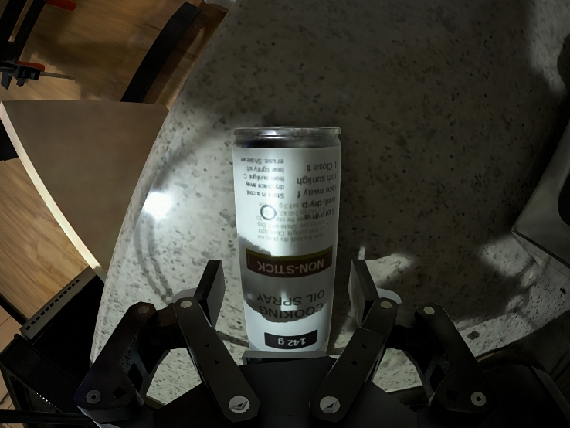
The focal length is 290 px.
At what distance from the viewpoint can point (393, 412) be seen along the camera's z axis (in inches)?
2.74

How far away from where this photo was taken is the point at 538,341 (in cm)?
22.0

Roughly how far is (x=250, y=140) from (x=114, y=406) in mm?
112

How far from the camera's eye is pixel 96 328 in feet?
0.715

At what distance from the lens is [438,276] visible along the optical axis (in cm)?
18.8

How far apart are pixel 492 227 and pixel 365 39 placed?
0.160m

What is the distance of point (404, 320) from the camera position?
111 millimetres

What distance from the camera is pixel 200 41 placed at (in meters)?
0.871

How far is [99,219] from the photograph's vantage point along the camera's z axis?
361 mm

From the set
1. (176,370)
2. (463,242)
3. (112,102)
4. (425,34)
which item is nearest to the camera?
(425,34)

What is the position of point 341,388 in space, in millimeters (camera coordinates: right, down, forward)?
(17, 52, 73)

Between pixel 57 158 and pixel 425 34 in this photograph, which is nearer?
pixel 425 34

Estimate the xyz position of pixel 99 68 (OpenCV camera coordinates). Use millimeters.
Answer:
(-761, -590, 889)

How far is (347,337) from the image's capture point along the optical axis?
0.206 meters

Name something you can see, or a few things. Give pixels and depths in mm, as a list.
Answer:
- white oil spray can (273,167): 114 mm

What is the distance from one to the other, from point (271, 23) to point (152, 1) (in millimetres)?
1101

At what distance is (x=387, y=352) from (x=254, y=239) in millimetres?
168

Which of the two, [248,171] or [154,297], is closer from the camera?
[248,171]
